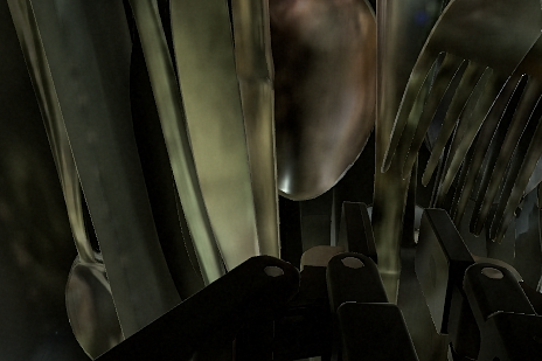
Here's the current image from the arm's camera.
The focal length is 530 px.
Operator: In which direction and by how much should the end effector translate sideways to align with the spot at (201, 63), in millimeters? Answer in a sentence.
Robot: The lateral offset of the spot at (201, 63) from the gripper fingertips is 58 mm to the left.
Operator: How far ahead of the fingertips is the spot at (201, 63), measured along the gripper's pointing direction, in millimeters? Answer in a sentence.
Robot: Looking down the gripper's axis, the fingertips are behind the spot at (201, 63) by 7 mm.
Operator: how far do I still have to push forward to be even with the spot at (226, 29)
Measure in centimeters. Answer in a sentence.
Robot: To be level with the spot at (226, 29), the gripper must still advance 0.5 cm.
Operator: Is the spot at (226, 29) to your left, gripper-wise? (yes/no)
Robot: Yes
